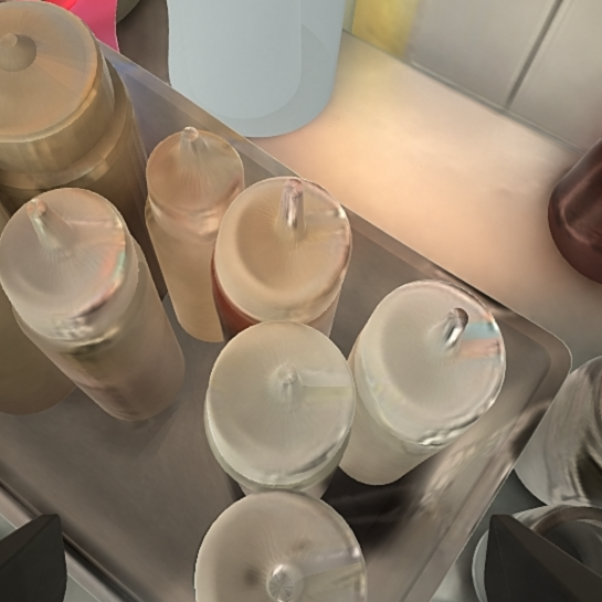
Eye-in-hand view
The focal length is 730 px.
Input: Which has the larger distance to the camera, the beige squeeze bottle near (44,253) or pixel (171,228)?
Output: pixel (171,228)
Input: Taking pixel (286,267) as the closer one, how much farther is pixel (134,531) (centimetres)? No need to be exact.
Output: 11
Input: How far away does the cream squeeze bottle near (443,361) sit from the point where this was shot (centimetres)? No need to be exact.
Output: 22
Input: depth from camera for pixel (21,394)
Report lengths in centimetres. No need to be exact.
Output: 34
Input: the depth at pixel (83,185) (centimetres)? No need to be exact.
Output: 26
